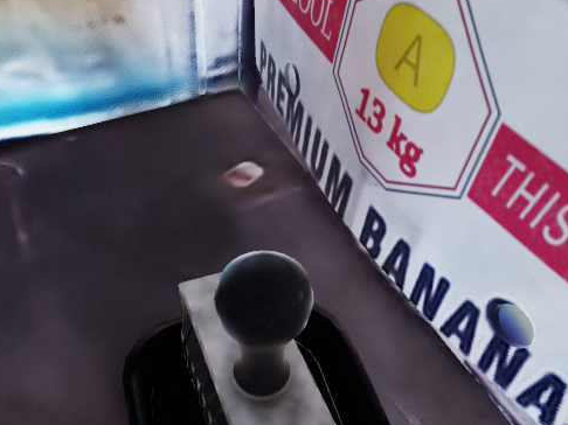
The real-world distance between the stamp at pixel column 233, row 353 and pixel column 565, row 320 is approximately eighteen centimetres.
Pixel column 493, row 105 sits thirty-three centimetres from the camera.
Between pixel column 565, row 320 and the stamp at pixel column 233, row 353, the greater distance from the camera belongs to pixel column 565, row 320.
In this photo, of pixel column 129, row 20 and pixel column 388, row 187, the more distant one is pixel column 129, row 20.
